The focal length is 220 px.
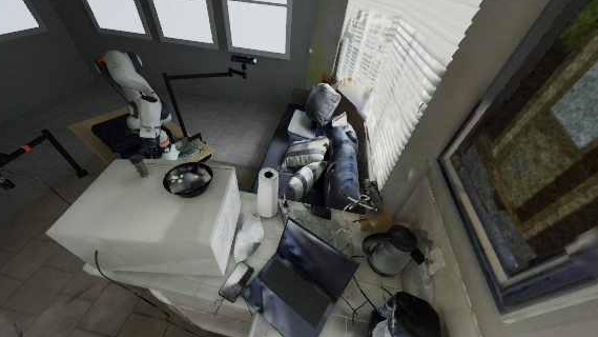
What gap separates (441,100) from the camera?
37.83 inches

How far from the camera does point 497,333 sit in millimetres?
495

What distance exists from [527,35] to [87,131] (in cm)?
276.2

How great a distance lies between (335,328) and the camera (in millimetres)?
808

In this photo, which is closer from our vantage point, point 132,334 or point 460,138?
point 460,138

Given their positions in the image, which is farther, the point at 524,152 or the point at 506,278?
the point at 524,152

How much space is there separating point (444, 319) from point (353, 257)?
404 mm

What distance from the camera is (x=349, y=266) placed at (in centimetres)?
80.2

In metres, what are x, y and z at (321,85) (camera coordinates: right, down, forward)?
(0.213, -0.816, 2.193)

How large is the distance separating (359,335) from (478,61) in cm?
107.0

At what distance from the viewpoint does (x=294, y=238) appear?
35.80 inches

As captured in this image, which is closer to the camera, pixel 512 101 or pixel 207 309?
pixel 512 101

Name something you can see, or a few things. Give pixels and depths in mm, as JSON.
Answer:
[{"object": "kettle", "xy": [393, 241], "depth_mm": 845}, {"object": "black phone", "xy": [244, 273], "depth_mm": 908}, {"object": "striped pillow", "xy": [293, 184], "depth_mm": 1457}, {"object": "laptop", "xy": [292, 281], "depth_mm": 898}, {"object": "black bowl", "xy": [186, 194], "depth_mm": 757}, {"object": "large white box", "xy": [117, 216], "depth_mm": 725}]

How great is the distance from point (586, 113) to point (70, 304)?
8.887 ft

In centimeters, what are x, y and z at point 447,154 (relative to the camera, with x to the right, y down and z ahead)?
(53.0, -4.7, 79.3)

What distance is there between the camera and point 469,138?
70.8 cm

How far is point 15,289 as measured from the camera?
153.7 cm

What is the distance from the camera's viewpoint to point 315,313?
2.695 feet
